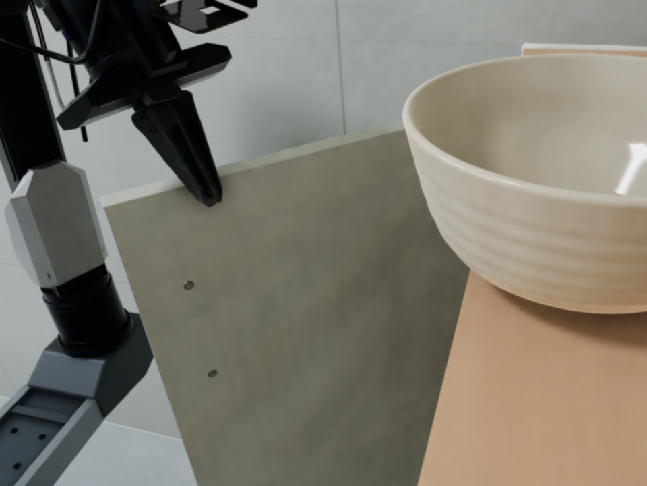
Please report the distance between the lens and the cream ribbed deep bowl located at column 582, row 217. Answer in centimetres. 16.0
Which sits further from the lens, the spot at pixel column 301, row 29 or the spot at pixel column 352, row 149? spot at pixel column 301, row 29
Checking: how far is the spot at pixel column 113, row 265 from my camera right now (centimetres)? 94.5
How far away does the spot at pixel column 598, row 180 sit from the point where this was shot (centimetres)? 26.8
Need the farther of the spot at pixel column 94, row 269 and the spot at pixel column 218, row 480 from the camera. spot at pixel column 94, row 269
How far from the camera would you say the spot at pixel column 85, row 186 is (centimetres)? 63.5
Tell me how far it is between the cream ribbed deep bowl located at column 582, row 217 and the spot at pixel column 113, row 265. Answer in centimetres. 88.8
